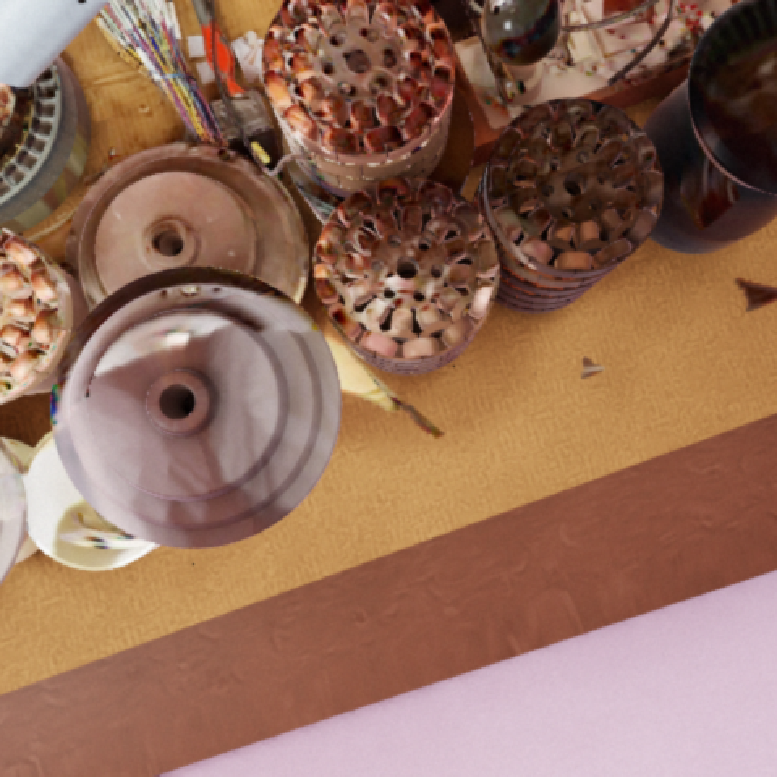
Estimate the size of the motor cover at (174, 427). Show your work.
Physical span ≈ 16.8 cm
Endpoints: (94, 508), (298, 304)
Apparent span = √((298 − 94)² + (508 − 304)²) = 288 px
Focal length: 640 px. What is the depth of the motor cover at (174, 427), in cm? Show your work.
Depth = focal length × physical span ÷ apparent span = 640 × 16.8 ÷ 288 = 37.3 cm
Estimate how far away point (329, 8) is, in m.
0.388
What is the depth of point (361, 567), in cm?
51.0
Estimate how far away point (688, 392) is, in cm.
53.2
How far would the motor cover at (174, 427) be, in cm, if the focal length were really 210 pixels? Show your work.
Depth = focal length × physical span ÷ apparent span = 210 × 16.8 ÷ 288 = 12.2 cm
